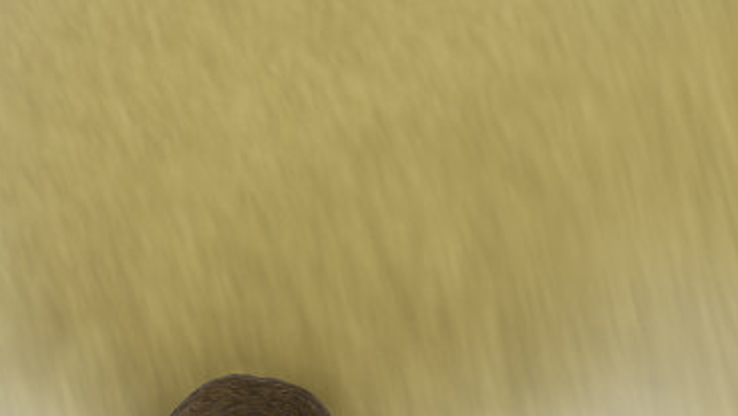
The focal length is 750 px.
Distance, the spot at <149, 13> to the spot at <133, 205>? Report lengths in cm. Format: JSON
Answer:
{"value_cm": 3.9}
Distance, the spot at <226, 17> to the spot at <385, 167>? Report lengths in cm. Format: JSON
Answer:
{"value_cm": 4.4}
Distance, the spot at <736, 274> to the spot at <308, 125>? Report lengths in cm. Format: JSON
Answer:
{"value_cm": 8.9}
